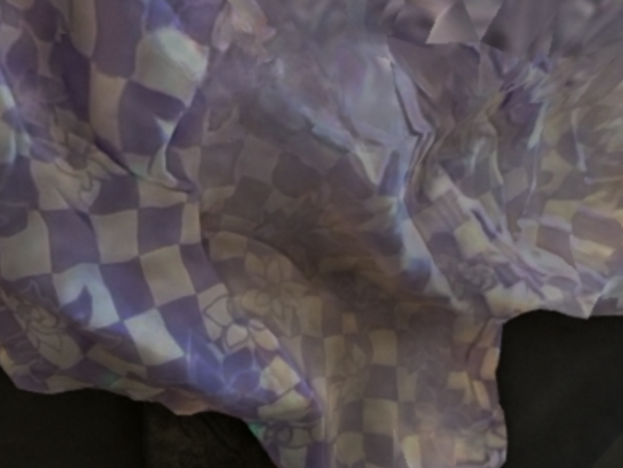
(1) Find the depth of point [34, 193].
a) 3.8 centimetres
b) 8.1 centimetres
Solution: b)
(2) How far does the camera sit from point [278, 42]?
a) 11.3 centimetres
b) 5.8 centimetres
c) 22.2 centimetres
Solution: a)
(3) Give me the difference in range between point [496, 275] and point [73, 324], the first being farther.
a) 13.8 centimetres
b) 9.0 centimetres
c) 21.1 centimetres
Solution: b)
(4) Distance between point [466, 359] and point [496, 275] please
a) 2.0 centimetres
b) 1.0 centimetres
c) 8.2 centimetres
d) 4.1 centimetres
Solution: d)
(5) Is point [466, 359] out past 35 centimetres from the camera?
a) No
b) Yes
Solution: a)
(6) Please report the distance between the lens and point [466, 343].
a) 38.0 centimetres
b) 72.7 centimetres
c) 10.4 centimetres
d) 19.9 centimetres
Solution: d)
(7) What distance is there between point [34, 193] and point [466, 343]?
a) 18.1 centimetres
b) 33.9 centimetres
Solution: a)
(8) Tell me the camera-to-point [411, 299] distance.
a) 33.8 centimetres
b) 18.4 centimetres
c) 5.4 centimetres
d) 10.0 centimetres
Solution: b)
